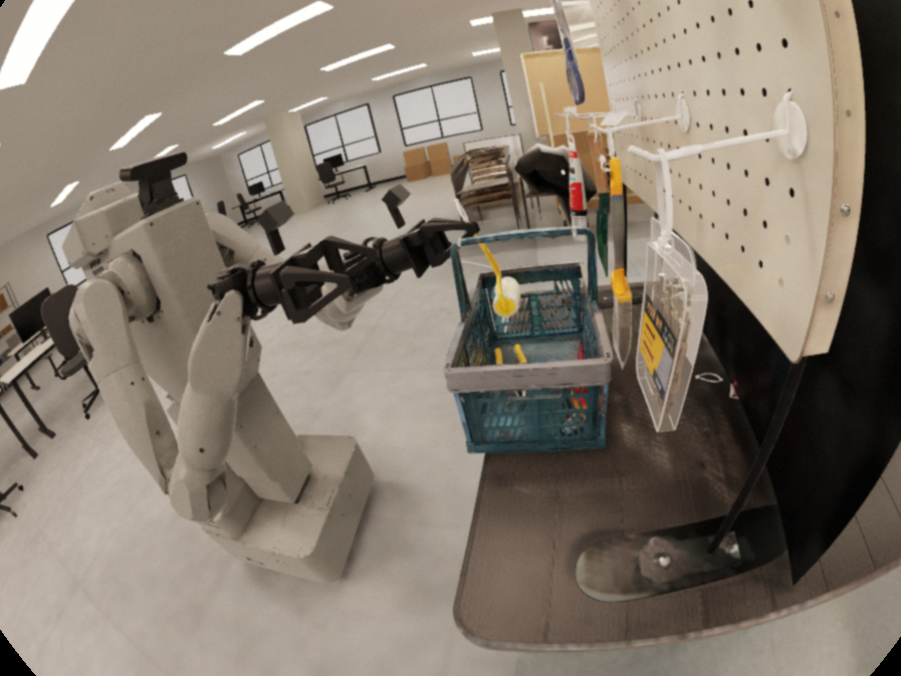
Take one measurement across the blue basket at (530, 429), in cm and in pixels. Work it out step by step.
Real size ≈ 29.7 cm
Edges: (520, 230), (532, 451)
Size in the image = √((532 - 520)² + (451 - 230)²) = 221 px
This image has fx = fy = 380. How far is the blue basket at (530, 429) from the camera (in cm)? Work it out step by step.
Distance = focal length × real size / size in the image = 380 × 29.7 / 221 = 51.1 cm
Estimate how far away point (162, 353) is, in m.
0.731
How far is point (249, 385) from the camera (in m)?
0.908
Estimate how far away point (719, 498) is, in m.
0.338
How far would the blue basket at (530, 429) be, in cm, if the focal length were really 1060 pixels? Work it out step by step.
Distance = focal length × real size / size in the image = 1060 × 29.7 / 221 = 142.5 cm
